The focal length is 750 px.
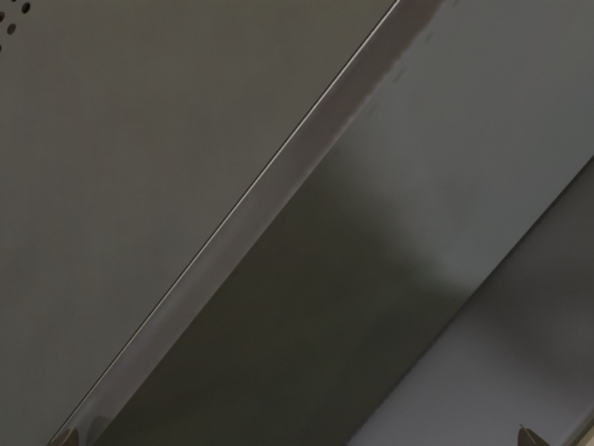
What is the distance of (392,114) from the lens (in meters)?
0.17

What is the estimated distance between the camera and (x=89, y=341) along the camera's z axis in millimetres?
185

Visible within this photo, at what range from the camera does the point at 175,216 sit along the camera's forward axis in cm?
18.0

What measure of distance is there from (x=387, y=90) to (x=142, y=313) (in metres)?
0.08

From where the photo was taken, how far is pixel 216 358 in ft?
0.63

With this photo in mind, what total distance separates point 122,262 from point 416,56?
86mm

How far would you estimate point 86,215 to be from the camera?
0.638ft

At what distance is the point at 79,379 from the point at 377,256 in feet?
0.29

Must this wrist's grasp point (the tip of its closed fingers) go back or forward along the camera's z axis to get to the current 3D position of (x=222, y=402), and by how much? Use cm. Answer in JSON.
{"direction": "forward", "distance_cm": 2.2}

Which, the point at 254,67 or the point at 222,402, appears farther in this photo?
the point at 222,402

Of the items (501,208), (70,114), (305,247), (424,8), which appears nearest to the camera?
(424,8)

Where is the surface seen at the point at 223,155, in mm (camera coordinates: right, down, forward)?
(-17, -16, 177)

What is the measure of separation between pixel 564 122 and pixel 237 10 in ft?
0.40

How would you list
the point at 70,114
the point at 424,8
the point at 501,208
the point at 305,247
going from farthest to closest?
the point at 501,208, the point at 70,114, the point at 305,247, the point at 424,8

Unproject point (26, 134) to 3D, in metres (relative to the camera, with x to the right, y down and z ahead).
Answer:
(-0.077, -0.025, 0.212)

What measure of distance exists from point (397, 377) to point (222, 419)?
0.10 metres

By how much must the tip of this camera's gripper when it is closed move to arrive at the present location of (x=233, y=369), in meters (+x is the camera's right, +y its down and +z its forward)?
(-0.017, -0.006, 0.014)

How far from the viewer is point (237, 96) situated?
7.06 inches

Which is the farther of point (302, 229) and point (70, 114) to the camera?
point (70, 114)

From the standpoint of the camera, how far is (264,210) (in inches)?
6.67

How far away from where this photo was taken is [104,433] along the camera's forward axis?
7.00 inches

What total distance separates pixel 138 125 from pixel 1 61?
6.3 centimetres

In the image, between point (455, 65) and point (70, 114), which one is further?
point (70, 114)

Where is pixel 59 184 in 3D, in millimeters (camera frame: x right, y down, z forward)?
(-65, -10, 202)

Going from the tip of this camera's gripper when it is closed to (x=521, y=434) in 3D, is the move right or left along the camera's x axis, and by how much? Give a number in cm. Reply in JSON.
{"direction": "right", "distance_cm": 5.3}

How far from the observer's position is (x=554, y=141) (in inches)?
9.88

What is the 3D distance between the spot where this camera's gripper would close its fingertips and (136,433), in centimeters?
4.1
